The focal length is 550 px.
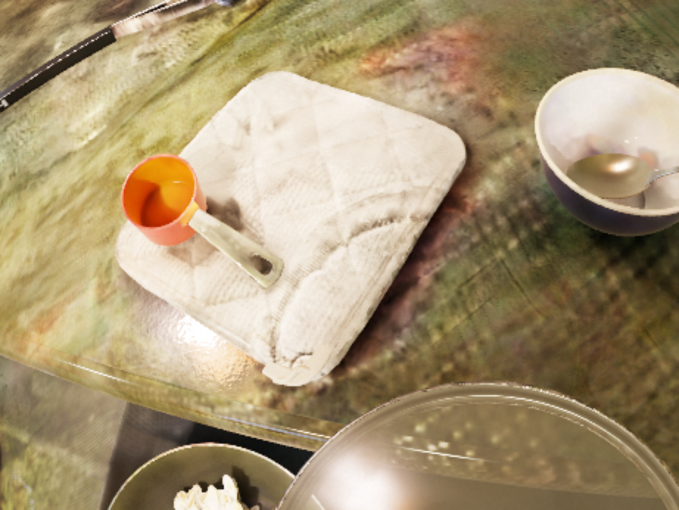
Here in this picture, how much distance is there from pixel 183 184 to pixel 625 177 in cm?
29.8

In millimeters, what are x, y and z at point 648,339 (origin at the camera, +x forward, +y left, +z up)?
(277, -175, -50)

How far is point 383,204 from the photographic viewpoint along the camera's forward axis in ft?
1.145

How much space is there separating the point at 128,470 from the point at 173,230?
28.0cm

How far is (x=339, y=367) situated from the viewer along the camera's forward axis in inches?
12.32

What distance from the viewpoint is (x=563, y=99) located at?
309mm

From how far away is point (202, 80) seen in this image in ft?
1.557

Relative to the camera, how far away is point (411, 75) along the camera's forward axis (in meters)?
0.422

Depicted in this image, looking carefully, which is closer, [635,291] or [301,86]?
[635,291]

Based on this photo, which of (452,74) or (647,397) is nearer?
(647,397)

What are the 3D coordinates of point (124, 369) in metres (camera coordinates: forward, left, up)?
(0.344, 0.145, -0.073)

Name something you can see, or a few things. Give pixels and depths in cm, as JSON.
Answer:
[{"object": "orange cup", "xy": [178, 208], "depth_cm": 37.6}]

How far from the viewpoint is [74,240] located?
16.21 inches

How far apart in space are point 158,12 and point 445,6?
0.293 meters

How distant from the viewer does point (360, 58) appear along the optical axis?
0.446 metres

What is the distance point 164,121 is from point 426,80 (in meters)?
0.225

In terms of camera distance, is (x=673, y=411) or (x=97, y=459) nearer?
(x=673, y=411)

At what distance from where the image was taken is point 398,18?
46.6 cm
